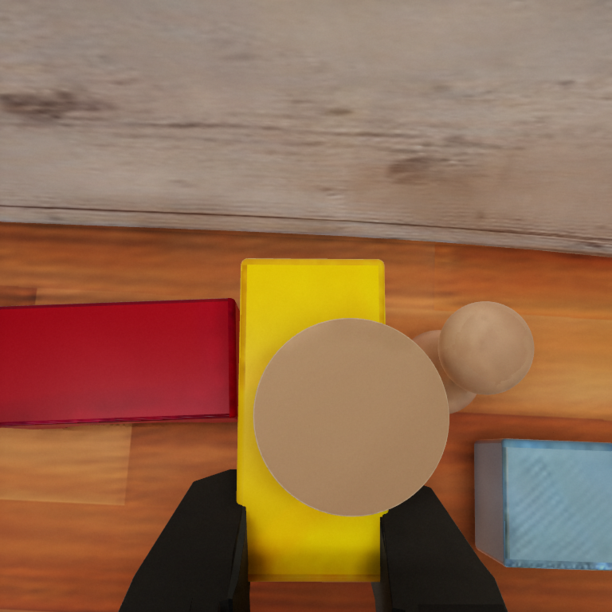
A straight line from the wooden cylinder at (327, 441) to pixel (239, 386) would be 36 mm long.
A straight line from pixel (111, 605) to pixel (469, 551) would be 112 mm long.
From the camera, pixel (590, 284) is more distant than pixel (433, 426) by 105 mm.
The range offset of pixel (437, 366) beyond the wooden cylinder at (327, 441) is 69 mm.
